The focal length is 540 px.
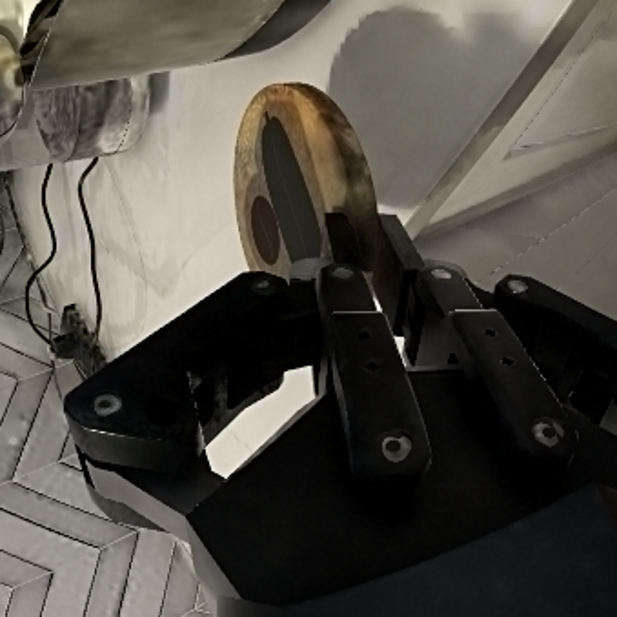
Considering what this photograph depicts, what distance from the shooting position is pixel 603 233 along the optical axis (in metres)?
0.570

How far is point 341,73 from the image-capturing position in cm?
27.9

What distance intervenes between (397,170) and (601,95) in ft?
1.047

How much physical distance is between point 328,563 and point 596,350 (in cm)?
7.8

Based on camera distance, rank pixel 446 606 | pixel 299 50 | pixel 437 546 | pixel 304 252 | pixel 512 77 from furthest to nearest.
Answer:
pixel 299 50 → pixel 512 77 → pixel 304 252 → pixel 437 546 → pixel 446 606

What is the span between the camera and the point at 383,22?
0.809ft

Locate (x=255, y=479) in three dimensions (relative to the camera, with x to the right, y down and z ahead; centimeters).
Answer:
(-0.8, 2.6, 8.0)

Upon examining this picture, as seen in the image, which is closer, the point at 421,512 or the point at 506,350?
the point at 421,512

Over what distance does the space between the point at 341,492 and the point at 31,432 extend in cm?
83.0

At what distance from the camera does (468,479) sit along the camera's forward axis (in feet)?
0.258

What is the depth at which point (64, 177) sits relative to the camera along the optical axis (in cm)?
65.6

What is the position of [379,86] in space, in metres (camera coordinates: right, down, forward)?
(0.039, -0.115, 0.264)

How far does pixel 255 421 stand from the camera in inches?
18.62

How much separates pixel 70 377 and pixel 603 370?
2.850 feet

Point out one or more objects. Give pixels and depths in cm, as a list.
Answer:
- black power plug (75, 324): 73.7 cm

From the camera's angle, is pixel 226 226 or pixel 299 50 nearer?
pixel 299 50

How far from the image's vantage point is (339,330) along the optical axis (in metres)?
0.099

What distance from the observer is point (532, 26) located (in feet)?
0.638
